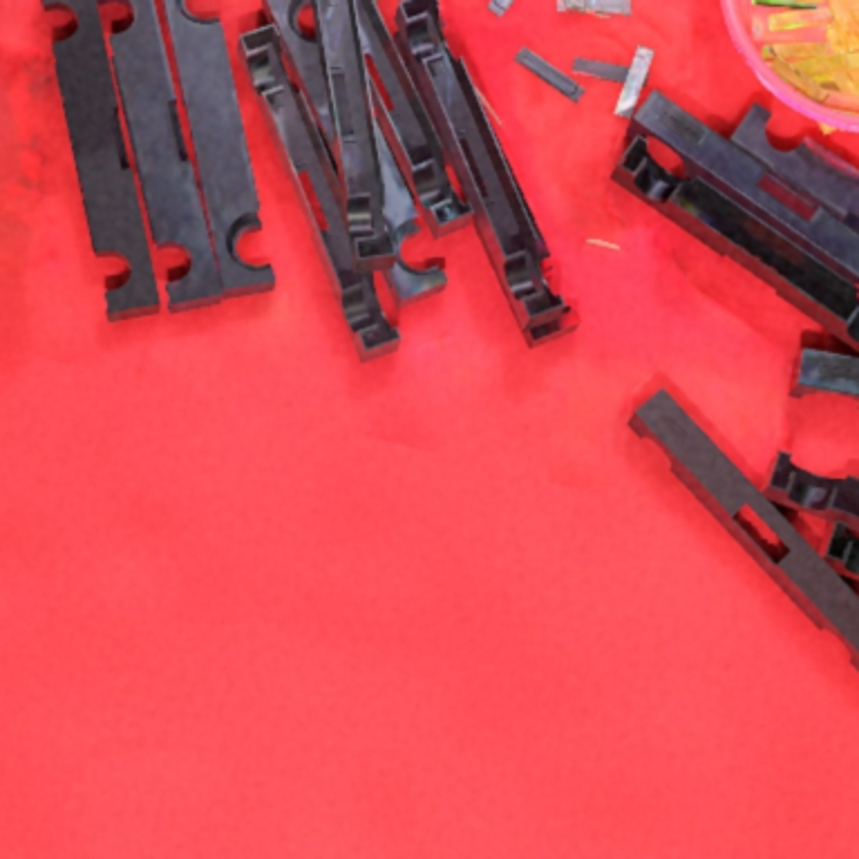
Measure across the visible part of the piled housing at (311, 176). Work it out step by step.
Actual size ≈ 20.3 cm
Edge pixels: (253, 31), (383, 355)
Apparent size = √((383 − 253)² + (355 − 31)²) = 349 px
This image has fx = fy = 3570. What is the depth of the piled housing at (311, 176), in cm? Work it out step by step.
Distance = focal length × actual size / apparent size = 3570 × 20.3 / 349 = 207.7 cm
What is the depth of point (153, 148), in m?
1.962
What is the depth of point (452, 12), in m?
2.023
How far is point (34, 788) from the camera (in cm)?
190.1
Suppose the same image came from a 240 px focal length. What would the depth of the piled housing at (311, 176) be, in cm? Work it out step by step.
Distance = focal length × actual size / apparent size = 240 × 20.3 / 349 = 14.0 cm
